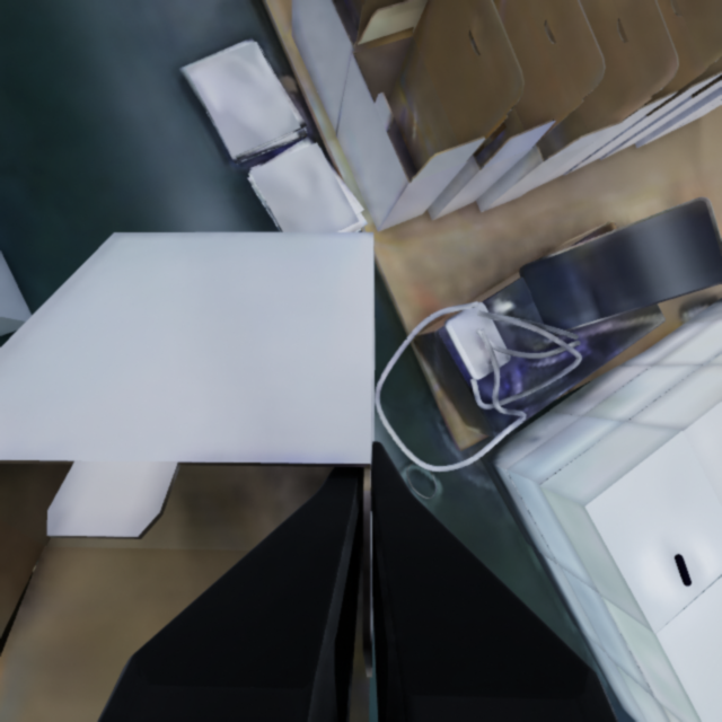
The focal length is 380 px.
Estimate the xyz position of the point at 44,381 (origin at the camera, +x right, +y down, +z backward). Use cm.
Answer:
(-8.1, 0.5, -9.8)

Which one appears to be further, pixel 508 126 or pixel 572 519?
pixel 508 126

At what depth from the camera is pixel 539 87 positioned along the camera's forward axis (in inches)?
11.15

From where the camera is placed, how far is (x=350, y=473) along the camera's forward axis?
8.4cm

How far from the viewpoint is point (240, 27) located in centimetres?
38.4

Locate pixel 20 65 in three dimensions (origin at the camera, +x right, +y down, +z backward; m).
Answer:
(-0.307, -0.266, -0.346)

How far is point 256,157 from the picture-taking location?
15.08 inches

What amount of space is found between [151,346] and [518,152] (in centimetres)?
31.7

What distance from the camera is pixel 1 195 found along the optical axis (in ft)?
1.117

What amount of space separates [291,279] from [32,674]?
0.133 metres

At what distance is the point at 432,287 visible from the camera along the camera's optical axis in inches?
15.82

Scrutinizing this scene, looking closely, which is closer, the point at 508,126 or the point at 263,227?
the point at 508,126

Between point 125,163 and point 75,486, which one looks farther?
point 125,163

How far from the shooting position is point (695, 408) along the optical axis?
12.00 inches

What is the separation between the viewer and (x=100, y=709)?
101 millimetres

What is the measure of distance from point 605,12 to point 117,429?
398 mm

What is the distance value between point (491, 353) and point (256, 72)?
350mm
